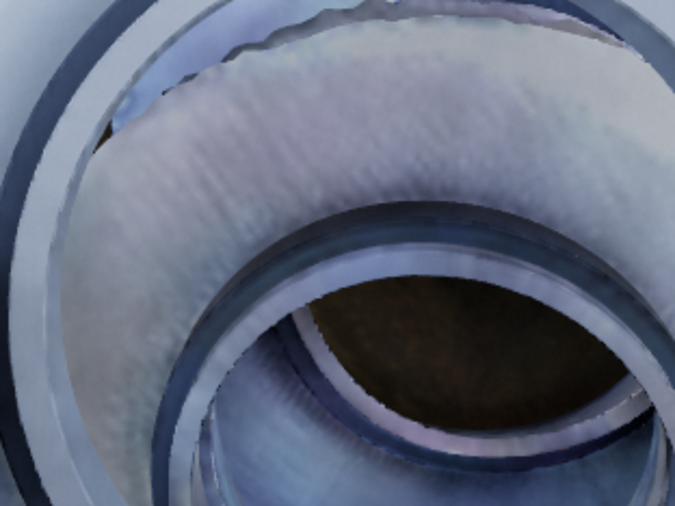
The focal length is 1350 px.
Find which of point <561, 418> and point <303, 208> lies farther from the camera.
point <561, 418>

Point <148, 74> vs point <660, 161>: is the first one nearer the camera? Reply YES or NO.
NO

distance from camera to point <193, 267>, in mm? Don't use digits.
one hundred sixty-six millimetres

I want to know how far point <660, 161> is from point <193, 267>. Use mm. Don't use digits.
fifty-seven millimetres

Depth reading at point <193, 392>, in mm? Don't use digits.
one hundred fifty-seven millimetres

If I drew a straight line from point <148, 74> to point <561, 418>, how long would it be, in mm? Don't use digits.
seventy-six millimetres

